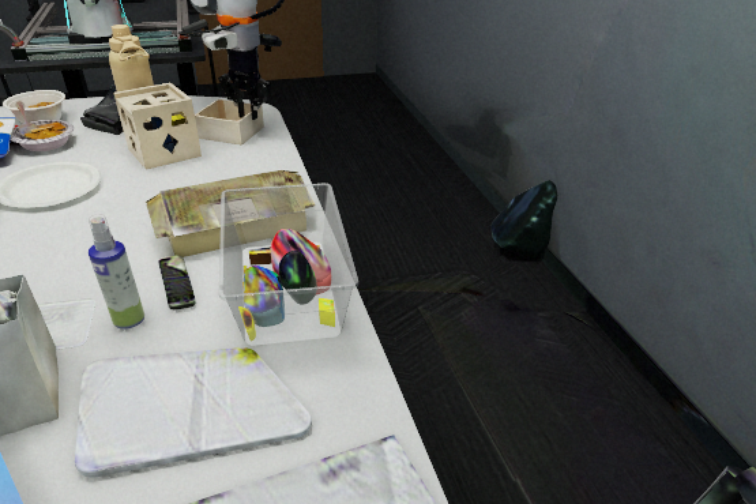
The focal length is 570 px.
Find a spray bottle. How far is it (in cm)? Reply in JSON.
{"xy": [120, 297], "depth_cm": 88.3}
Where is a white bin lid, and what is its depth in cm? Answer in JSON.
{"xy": [113, 422], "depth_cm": 76.0}
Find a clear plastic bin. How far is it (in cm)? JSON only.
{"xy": [248, 222], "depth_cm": 108.3}
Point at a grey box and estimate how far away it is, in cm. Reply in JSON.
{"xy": [7, 376], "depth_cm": 73.6}
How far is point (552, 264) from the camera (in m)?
2.33
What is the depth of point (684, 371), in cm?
171.6
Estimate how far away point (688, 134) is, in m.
1.56
